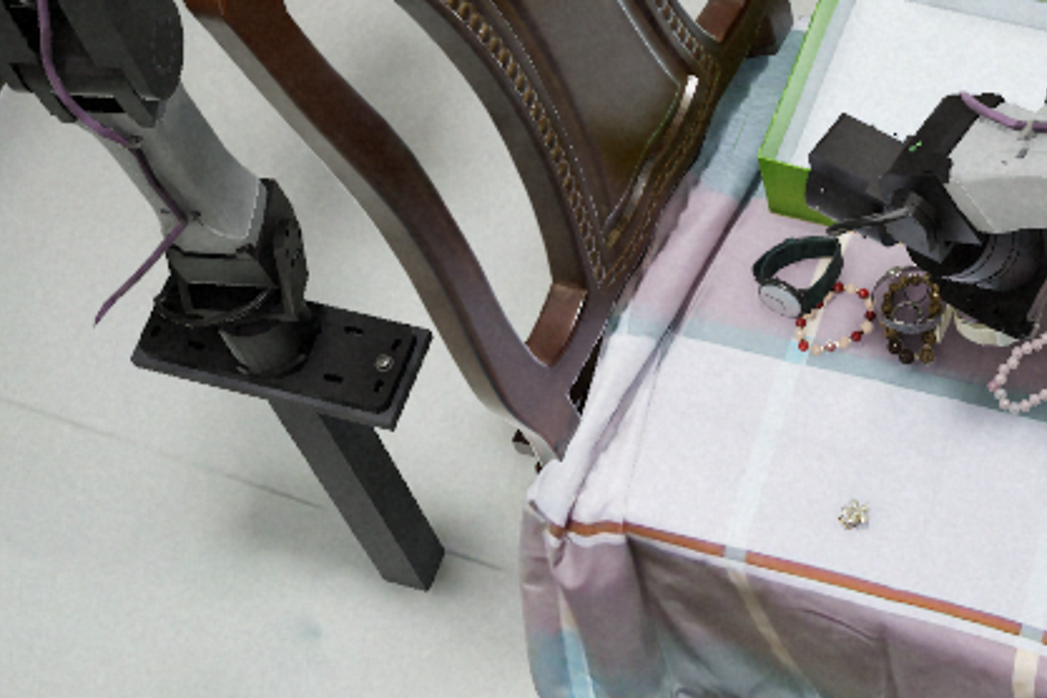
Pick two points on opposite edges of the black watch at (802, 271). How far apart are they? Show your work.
Real size ≈ 5.3 cm
Edges: (776, 245), (827, 296)
Apparent size = √((827 − 776)² + (296 − 245)²) = 72 px
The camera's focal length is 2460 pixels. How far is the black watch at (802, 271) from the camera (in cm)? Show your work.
Depth = focal length × real size ÷ apparent size = 2460 × 5.3 ÷ 72 = 181.1 cm
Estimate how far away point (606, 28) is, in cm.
160.1
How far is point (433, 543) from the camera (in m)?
2.127
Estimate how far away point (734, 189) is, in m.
1.776
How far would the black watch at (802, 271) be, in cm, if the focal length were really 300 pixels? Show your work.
Depth = focal length × real size ÷ apparent size = 300 × 5.3 ÷ 72 = 22.1 cm
